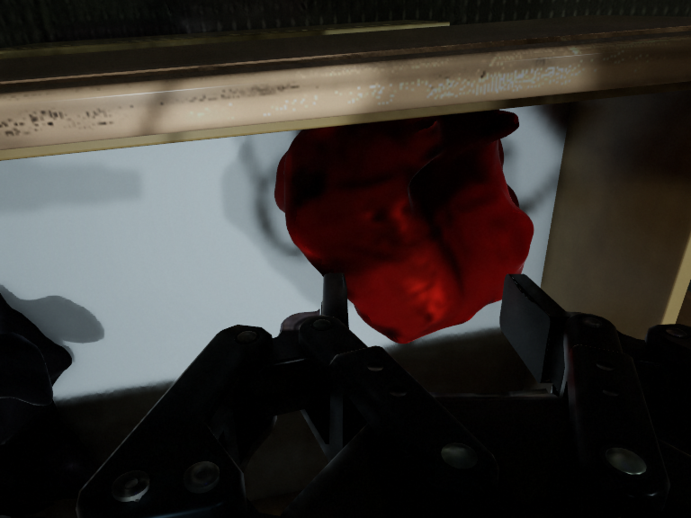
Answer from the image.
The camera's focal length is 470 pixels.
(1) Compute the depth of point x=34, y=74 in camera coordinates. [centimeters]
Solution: 21.3 centimeters
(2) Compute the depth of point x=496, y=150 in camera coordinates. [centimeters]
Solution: 33.2 centimeters
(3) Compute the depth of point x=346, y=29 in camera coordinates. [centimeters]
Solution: 63.6 centimeters
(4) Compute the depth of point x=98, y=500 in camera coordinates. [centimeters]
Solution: 6.9 centimeters
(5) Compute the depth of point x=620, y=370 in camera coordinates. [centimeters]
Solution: 9.4 centimeters
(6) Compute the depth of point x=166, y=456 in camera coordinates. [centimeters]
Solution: 7.8 centimeters
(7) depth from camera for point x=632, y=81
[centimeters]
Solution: 20.1 centimeters
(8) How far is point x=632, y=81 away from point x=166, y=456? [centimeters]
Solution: 22.4 centimeters
